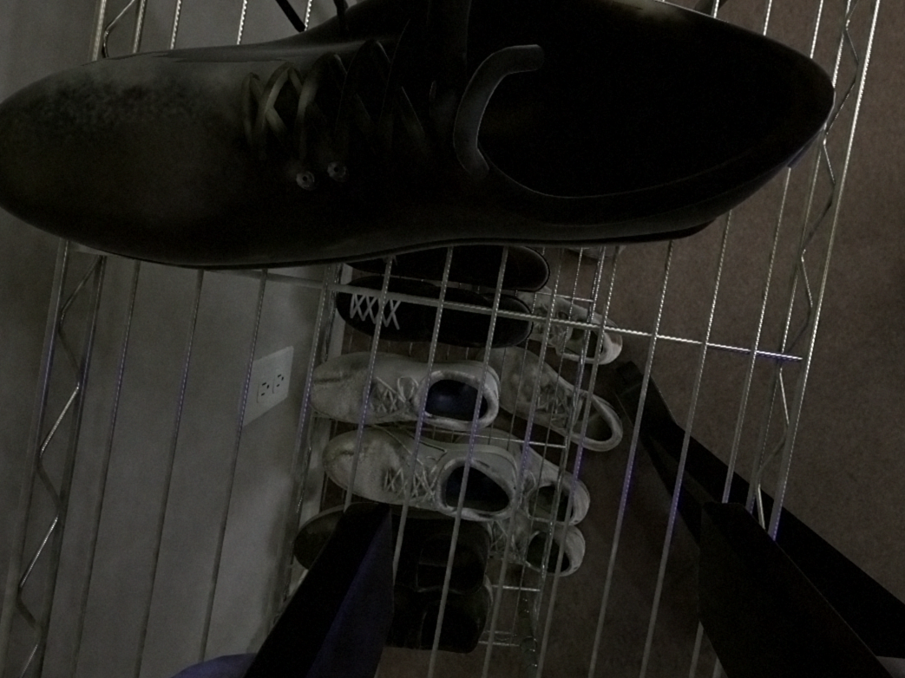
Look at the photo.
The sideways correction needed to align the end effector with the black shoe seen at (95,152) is fifteen centimetres left.
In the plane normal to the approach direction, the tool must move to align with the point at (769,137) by seven centimetres right and nine centimetres up.
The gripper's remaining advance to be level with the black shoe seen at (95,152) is seven centimetres.
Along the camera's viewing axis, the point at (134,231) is fifteen centimetres out.
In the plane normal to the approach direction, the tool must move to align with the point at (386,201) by five centimetres left and seven centimetres up.
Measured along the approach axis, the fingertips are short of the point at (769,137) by six centimetres.
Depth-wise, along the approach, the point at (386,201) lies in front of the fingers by seven centimetres.
